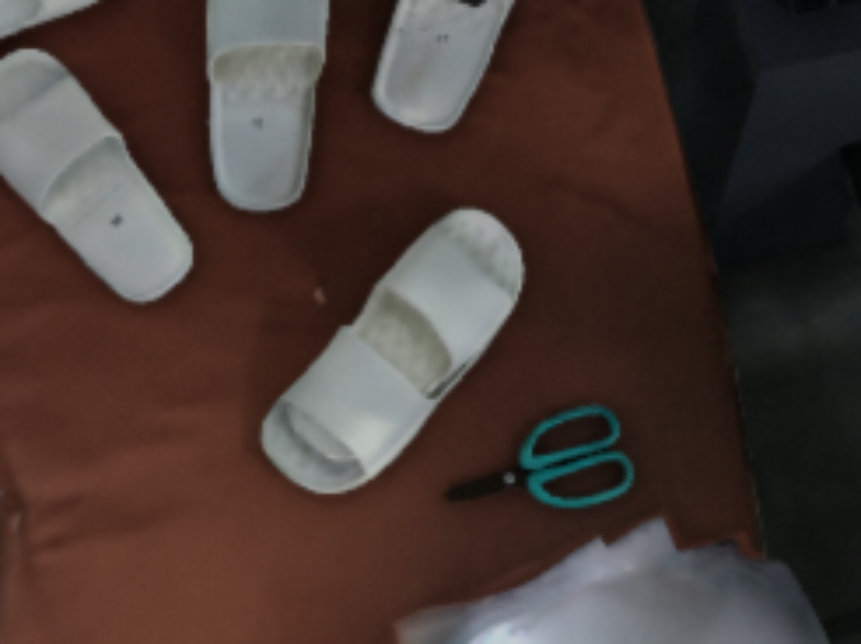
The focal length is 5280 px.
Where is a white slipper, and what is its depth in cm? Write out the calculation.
Location: (257, 127)
Edge pixels: (206, 70), (322, 70)
Span in the image = 322 - 206 = 116 px
True span ~ 9.5 cm
Distance = focal length * true span / span in the image = 5280 * 9.5 / 116 = 432.4 cm
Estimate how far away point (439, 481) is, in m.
4.291
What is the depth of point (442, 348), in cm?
429.3
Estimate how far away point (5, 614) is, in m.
4.239
